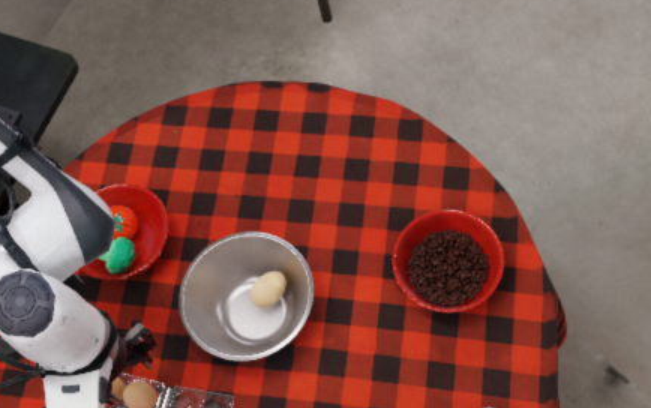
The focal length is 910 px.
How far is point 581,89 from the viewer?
232.4 centimetres

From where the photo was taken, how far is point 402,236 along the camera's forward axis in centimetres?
135.2

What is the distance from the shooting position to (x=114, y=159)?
1.536m

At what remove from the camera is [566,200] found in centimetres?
219.9

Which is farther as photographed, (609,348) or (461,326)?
(609,348)

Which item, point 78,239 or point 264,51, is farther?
point 264,51

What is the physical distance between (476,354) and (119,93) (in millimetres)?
1505

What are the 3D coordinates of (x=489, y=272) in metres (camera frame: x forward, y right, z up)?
(1.349, 0.246, -0.102)

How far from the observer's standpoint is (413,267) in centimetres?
136.3

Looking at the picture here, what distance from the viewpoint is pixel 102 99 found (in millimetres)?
2493

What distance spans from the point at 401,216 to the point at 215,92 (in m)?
0.399

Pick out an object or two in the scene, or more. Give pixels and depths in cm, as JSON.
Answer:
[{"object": "metal bowl", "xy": [222, 335], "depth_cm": 136.8}, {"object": "red bowl", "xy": [428, 221], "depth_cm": 137.0}, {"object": "green toy broccoli", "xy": [125, 248], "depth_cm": 141.1}]

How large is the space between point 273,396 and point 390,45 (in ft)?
4.437

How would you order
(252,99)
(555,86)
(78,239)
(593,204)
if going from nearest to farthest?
(78,239) → (252,99) → (593,204) → (555,86)

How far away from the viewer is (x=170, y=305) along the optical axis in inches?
55.53

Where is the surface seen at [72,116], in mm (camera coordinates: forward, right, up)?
(2482, -681, 236)

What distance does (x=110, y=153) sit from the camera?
154.2cm

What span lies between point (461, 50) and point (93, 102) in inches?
39.36
